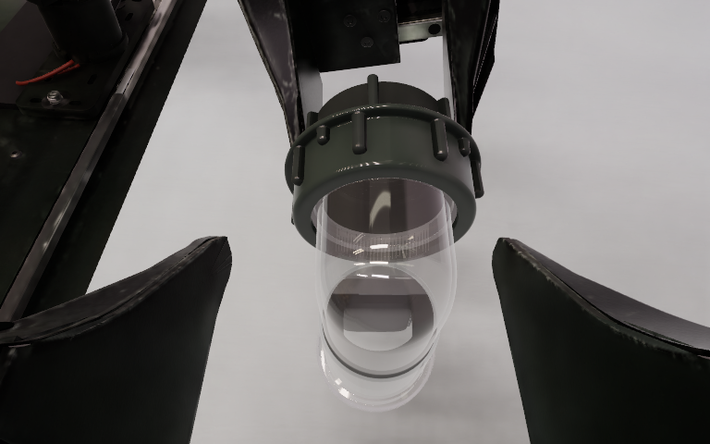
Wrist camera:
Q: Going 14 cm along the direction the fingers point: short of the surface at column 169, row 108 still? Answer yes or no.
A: yes
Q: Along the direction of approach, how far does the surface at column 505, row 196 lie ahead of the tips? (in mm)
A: roughly 182 mm
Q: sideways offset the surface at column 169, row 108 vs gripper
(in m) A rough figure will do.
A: left by 0.19 m
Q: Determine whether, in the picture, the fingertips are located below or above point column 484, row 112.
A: below
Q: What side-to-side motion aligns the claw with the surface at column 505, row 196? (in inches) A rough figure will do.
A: right by 5 in
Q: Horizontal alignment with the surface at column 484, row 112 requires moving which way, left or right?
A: right
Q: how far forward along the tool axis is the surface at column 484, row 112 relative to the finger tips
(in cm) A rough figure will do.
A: roughly 29 cm
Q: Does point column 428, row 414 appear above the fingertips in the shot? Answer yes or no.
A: no
